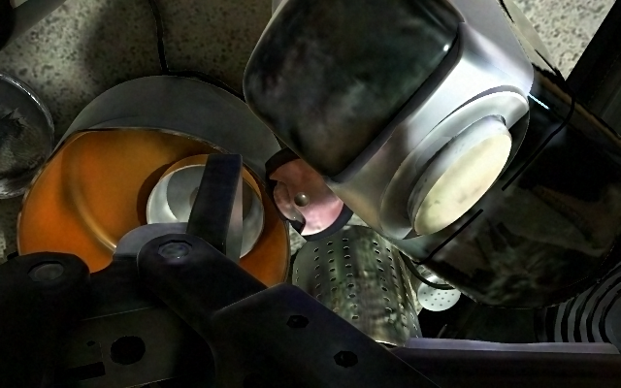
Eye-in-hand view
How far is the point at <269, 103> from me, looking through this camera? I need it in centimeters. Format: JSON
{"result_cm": 27.8}

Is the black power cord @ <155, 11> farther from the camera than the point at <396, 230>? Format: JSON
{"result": true}

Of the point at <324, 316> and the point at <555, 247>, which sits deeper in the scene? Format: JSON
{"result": "point at <555, 247>"}

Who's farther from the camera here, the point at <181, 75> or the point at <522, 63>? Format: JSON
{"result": "point at <181, 75>"}

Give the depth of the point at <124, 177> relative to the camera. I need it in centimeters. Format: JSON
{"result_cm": 71.9}

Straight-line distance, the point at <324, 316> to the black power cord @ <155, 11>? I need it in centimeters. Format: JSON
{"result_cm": 58.0}

